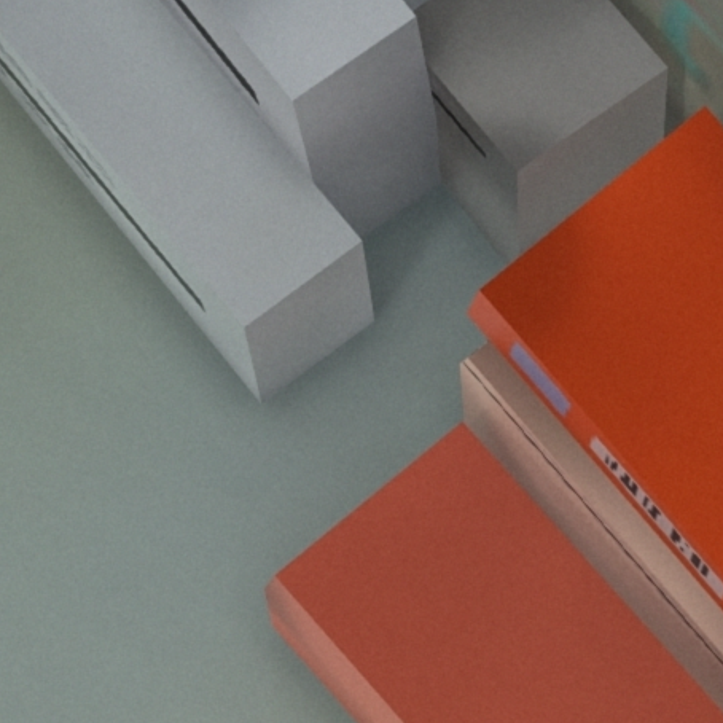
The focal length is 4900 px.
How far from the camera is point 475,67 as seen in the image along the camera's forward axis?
105.4cm

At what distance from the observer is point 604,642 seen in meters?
1.02

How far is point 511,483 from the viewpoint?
3.394 ft

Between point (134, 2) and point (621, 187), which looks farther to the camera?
point (134, 2)

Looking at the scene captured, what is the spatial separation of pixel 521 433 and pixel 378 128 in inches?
3.01

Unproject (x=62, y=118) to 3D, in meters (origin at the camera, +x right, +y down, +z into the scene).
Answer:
(-0.066, -0.054, 1.086)

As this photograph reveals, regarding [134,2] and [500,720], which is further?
[134,2]

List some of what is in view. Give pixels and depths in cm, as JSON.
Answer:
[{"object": "white box", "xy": [241, 246], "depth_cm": 106.1}]

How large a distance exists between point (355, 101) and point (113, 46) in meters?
0.07

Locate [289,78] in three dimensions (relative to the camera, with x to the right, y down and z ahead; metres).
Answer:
(-0.015, -0.059, 1.029)

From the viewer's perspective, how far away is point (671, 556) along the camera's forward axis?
102.5 cm

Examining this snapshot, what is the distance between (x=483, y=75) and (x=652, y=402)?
0.09 m

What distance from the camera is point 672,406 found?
3.297 ft

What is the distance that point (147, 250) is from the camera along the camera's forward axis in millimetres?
1103

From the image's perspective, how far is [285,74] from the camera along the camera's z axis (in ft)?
3.38

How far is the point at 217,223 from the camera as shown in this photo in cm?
106.3

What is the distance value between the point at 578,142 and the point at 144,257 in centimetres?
11.6
